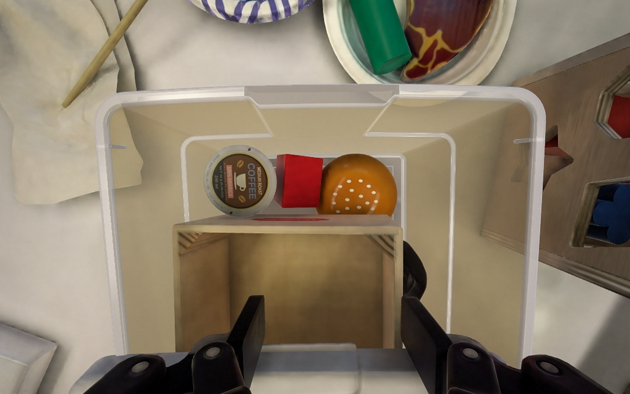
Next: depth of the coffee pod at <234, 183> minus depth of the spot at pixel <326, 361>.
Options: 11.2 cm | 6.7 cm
6.7 cm
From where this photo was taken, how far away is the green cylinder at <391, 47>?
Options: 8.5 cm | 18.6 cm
18.6 cm
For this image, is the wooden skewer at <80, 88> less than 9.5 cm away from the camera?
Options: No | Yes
No
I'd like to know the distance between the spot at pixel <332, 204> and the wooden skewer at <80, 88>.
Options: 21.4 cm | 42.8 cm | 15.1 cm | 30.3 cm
21.4 cm
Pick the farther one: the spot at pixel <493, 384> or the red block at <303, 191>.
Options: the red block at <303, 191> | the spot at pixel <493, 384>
the red block at <303, 191>
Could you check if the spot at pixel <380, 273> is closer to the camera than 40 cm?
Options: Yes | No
Yes
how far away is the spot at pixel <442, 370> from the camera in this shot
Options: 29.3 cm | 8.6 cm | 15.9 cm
8.6 cm
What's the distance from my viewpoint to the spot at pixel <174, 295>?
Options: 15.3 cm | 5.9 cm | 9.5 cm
15.3 cm
